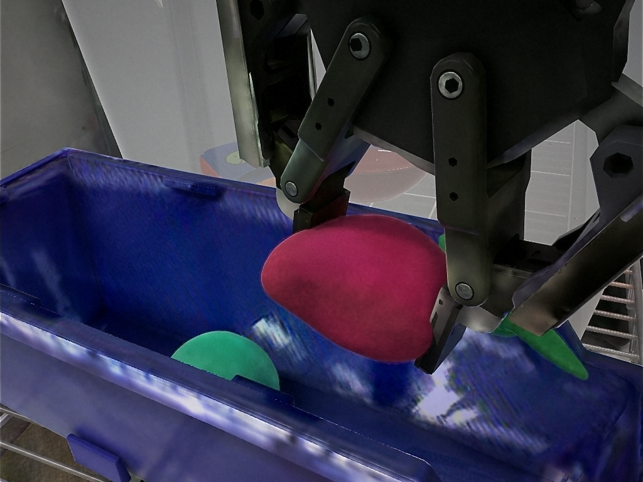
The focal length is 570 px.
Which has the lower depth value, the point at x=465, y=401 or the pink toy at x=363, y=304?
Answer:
The pink toy at x=363, y=304 is in front.
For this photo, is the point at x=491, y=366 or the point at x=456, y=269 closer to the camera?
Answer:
Closer: the point at x=456, y=269
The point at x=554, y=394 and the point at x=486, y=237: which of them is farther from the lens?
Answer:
That would be the point at x=554, y=394.
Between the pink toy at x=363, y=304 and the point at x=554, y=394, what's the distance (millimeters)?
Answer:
approx 162 millimetres
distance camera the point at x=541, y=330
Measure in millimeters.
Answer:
Around 144 millimetres.
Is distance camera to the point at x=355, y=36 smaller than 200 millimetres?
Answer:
Yes
